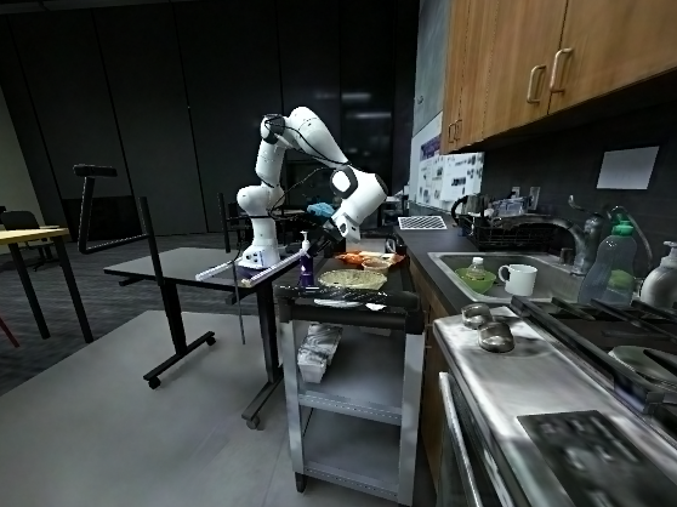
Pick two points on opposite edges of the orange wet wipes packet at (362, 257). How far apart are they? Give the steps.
Physical size ≈ 27.1 cm
Edge pixels: (339, 255), (398, 261)
Size in the image = √((398 - 339)² + (261 - 255)²) = 59 px
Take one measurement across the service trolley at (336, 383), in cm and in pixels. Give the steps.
Physical size ≈ 44.7 cm
Edge pixels: (285, 389), (422, 374)
Size in the image = √((422 - 285)² + (389 - 374)²) = 138 px
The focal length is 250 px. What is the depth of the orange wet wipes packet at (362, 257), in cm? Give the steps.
Depth = focal length · physical size / size in the image = 250 · 27.1 / 59 = 114.8 cm
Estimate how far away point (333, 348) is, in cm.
102.6
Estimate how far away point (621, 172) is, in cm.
85.6
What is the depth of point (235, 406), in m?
1.461
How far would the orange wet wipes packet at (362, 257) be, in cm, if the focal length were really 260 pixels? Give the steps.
Depth = focal length · physical size / size in the image = 260 · 27.1 / 59 = 119.4 cm
